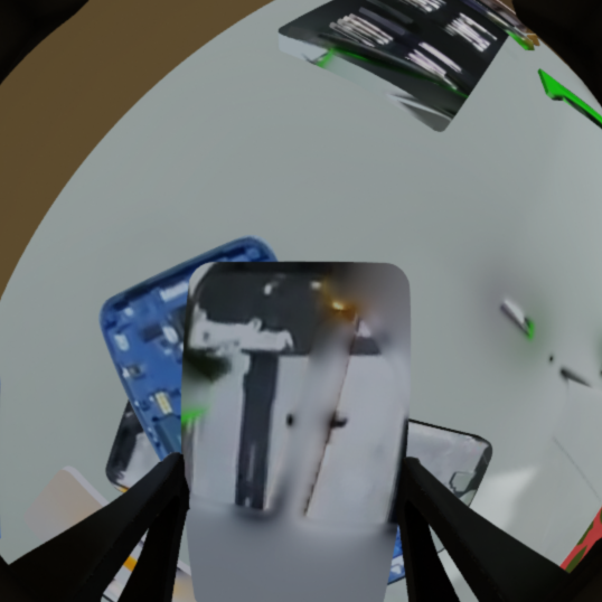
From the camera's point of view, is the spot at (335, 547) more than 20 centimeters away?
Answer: nope
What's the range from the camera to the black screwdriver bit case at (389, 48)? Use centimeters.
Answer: I'd estimate 13.1 centimeters.
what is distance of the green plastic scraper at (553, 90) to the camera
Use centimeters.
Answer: That's 14.7 centimeters.
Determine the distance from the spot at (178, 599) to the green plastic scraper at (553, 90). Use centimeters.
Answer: Approximately 42.9 centimeters.
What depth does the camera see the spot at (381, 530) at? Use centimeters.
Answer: The spot at (381, 530) sits about 8.5 centimeters away.
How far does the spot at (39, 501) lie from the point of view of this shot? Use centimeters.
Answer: Its depth is about 10.9 centimeters.
